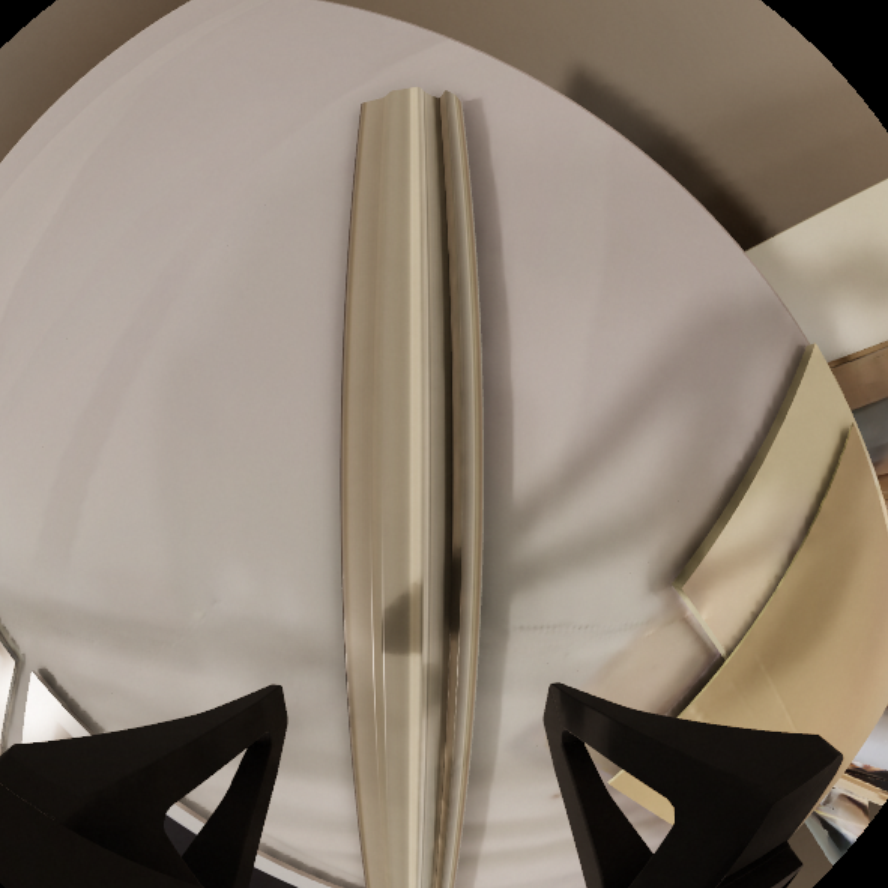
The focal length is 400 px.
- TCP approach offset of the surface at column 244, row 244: 42 mm.
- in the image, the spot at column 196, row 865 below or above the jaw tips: Below.
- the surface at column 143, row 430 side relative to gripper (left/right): Left.
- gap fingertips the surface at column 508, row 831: 108 mm.
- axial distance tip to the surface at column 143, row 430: 35 mm.
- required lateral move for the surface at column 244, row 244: Left.
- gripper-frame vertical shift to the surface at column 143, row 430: Up: 76 mm.
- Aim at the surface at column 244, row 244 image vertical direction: Up.
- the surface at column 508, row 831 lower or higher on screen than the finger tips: Lower.
